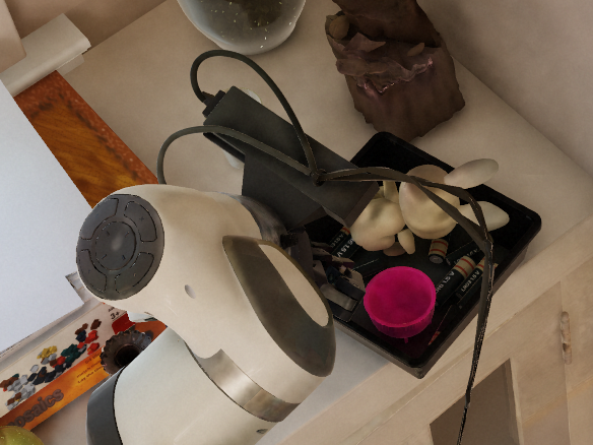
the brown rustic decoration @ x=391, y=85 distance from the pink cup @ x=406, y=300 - 0.2 meters
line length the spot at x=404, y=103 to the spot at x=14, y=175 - 0.3 meters
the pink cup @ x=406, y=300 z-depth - 1.5 meters
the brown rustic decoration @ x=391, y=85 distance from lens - 1.6 meters
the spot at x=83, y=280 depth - 1.2 meters
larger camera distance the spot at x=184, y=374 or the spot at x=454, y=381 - the spot at x=454, y=381
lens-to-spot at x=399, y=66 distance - 1.5 meters
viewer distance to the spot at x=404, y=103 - 1.6 meters
